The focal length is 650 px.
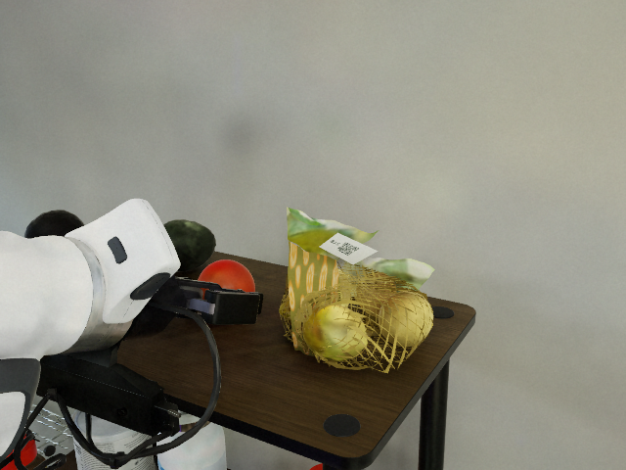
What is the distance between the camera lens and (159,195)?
1.05m

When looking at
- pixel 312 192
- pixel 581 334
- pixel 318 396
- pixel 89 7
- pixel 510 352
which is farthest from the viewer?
pixel 89 7

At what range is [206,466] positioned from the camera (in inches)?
28.01

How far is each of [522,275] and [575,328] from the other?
85mm

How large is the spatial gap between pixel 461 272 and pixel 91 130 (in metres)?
0.67

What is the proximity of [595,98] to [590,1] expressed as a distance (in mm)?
99

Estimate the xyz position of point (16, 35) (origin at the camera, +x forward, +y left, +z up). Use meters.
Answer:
(1.126, 0.518, 0.347)

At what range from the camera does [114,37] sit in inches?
39.81

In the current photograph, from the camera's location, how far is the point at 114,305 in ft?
1.53

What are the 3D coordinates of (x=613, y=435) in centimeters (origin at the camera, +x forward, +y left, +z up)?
(77.1, -35.9, -23.9)

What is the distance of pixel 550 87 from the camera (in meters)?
0.71

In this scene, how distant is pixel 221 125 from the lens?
0.95 metres

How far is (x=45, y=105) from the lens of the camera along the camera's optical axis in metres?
1.13

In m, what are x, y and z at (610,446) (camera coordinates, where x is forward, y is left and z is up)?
(0.776, -0.358, -0.254)

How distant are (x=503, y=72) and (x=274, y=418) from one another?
0.47 meters

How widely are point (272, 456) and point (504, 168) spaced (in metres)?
0.62

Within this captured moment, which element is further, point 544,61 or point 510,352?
point 510,352

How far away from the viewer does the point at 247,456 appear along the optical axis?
110.1 centimetres

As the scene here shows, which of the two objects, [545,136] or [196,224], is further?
[196,224]

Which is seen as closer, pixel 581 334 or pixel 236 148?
pixel 581 334

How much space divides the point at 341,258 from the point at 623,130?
0.33m

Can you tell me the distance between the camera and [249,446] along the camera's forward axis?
3.581 ft

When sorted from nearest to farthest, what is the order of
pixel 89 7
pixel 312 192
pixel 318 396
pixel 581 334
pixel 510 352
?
pixel 318 396
pixel 581 334
pixel 510 352
pixel 312 192
pixel 89 7
